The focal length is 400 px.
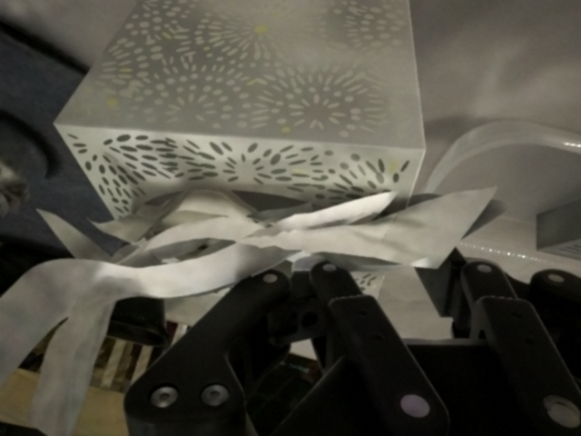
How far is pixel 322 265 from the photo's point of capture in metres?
0.125

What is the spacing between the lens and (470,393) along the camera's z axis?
0.082 m

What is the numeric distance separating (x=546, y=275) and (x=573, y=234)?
19.8 centimetres

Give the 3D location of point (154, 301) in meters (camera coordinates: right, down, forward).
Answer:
(-0.160, 0.098, 0.475)

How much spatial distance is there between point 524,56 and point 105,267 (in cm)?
23.3

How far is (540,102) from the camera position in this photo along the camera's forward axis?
24.1 centimetres

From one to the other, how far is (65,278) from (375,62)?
115 mm

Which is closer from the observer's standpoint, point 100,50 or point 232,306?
point 232,306

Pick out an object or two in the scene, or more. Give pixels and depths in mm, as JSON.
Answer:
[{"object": "paper wipe", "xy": [22, 317], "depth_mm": 97}]

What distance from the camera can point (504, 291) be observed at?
112mm

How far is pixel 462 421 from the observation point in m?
0.076

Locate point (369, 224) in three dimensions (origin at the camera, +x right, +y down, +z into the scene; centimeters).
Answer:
(2.4, 0.2, 12.4)

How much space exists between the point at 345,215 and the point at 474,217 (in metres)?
0.036

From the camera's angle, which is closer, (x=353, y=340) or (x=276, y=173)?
(x=353, y=340)

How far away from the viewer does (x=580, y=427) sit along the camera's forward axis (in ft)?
0.222

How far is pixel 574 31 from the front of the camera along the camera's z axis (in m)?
0.206

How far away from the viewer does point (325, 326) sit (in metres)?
0.126

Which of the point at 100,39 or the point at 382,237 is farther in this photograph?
the point at 100,39
